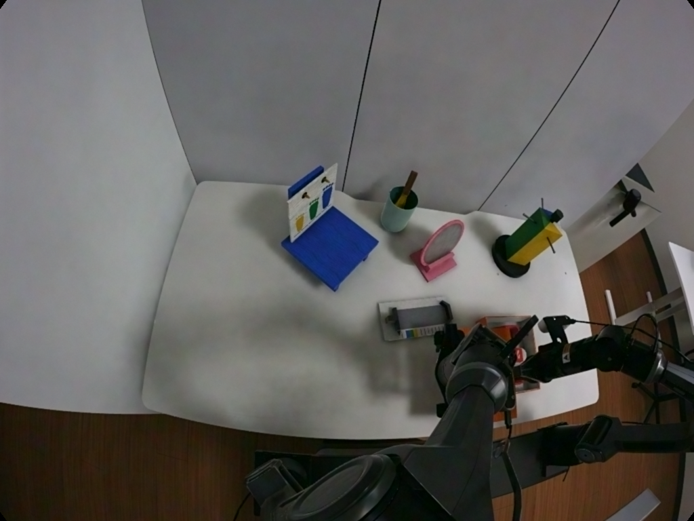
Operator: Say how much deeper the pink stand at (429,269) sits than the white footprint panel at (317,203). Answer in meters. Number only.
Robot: 0.095
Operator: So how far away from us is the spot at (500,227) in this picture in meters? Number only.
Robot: 0.802
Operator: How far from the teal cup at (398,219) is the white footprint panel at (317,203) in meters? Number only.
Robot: 0.204
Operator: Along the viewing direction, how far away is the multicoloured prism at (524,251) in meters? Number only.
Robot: 0.664
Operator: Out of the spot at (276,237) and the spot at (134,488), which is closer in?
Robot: spot at (276,237)
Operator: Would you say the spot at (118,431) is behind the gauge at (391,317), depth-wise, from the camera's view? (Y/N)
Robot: Y.
